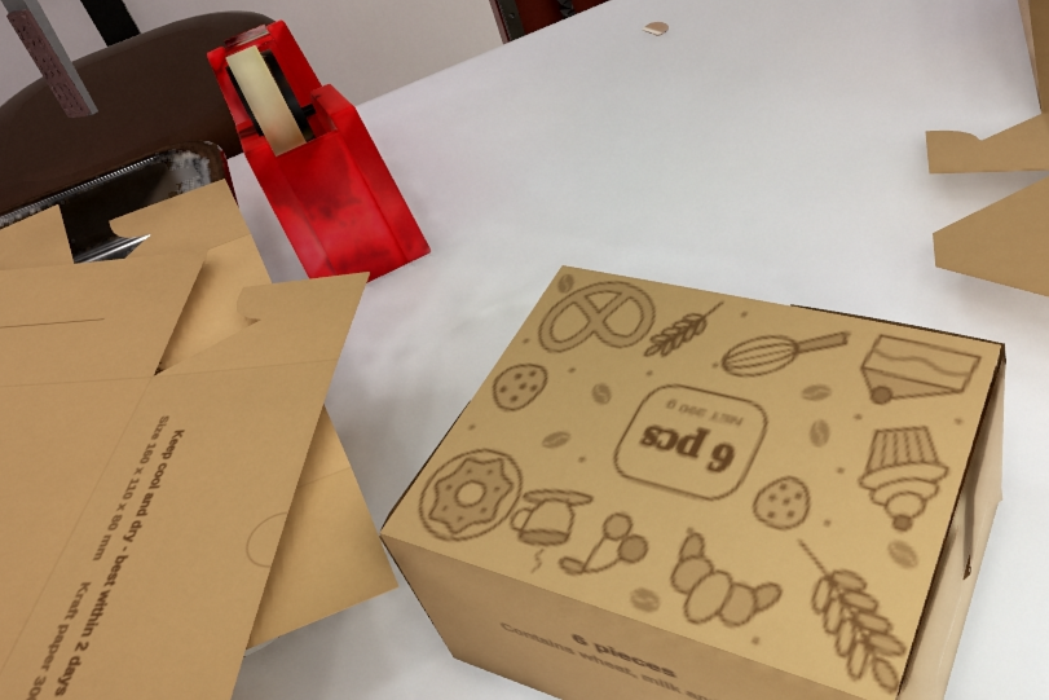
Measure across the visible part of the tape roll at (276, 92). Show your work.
Actual size ≈ 2.4 cm
Edges: (245, 110), (290, 88)
Size in the image = √((290 − 245)² + (110 − 88)²) = 50 px
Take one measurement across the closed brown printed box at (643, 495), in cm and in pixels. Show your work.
Actual size ≈ 17.7 cm
Edges: (426, 459), (984, 553)
Size in the image = √((984 − 426)² + (553 − 459)²) = 566 px
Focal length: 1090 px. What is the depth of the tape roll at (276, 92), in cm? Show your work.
Depth = focal length × actual size ÷ size in the image = 1090 × 2.4 ÷ 50 = 52.3 cm
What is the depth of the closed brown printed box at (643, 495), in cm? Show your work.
Depth = focal length × actual size ÷ size in the image = 1090 × 17.7 ÷ 566 = 34.1 cm
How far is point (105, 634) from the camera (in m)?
0.330
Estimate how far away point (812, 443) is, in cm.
32.7
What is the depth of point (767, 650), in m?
0.283
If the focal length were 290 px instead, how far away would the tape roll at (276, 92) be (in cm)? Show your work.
Depth = focal length × actual size ÷ size in the image = 290 × 2.4 ÷ 50 = 13.9 cm
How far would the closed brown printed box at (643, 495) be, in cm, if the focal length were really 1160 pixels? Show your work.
Depth = focal length × actual size ÷ size in the image = 1160 × 17.7 ÷ 566 = 36.3 cm
